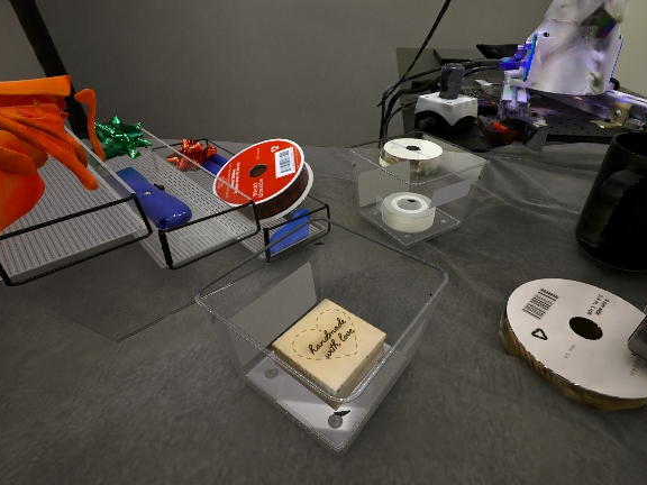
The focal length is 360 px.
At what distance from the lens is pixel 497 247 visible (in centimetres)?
33.5

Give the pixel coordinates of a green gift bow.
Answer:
[129, 133]

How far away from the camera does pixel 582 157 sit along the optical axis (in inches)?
18.99

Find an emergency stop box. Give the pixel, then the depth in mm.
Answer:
(431, 113), 587 mm

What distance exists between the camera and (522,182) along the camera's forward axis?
1.471ft

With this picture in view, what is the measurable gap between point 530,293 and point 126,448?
10.85 inches

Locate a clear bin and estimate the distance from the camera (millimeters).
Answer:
(261, 287), 220 millimeters

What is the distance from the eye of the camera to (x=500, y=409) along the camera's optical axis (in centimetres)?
20.6

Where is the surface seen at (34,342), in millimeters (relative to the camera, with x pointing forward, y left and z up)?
(265, 199, -70)

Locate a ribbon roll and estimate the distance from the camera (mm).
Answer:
(582, 358), 207 mm

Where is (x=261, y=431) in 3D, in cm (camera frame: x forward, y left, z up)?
(20.4, 3.4, -10.7)

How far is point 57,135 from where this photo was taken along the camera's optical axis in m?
0.29

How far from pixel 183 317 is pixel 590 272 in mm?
347

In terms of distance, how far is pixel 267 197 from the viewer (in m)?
0.34

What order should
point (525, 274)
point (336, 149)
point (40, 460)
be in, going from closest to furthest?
point (40, 460) < point (525, 274) < point (336, 149)

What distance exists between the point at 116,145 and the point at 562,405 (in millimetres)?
451

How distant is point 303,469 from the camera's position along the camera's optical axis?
0.613 ft

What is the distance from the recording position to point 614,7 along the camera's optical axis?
1.690 ft

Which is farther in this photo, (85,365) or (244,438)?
(85,365)

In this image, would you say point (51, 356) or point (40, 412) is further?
point (51, 356)

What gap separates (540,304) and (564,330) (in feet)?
0.08
